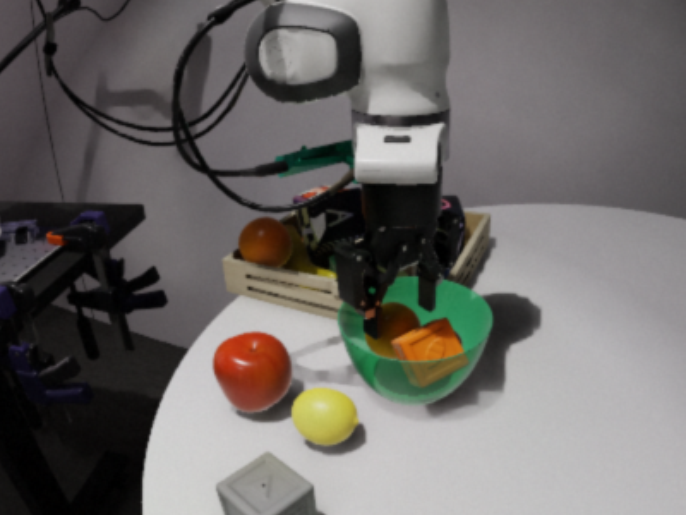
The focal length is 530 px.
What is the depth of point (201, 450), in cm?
44.7
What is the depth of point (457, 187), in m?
1.210
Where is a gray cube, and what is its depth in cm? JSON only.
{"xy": [268, 486], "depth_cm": 34.6}
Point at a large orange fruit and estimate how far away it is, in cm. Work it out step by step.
Position in the image: (261, 246)
Edges: (238, 242), (291, 242)
Size in pixels = 291 - 238 = 53 px
Real size ≈ 7.1 cm
Depth = focal length * real size / size in pixels = 530 * 7.1 / 53 = 71.0 cm
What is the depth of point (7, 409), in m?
0.811
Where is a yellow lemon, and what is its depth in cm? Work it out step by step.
Position in the image: (318, 421)
Edges: (291, 416), (358, 416)
Size in pixels = 358 - 291 = 67 px
Real size ≈ 5.8 cm
Depth = focal length * real size / size in pixels = 530 * 5.8 / 67 = 45.9 cm
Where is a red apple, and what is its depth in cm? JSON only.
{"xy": [237, 361], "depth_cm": 46.9}
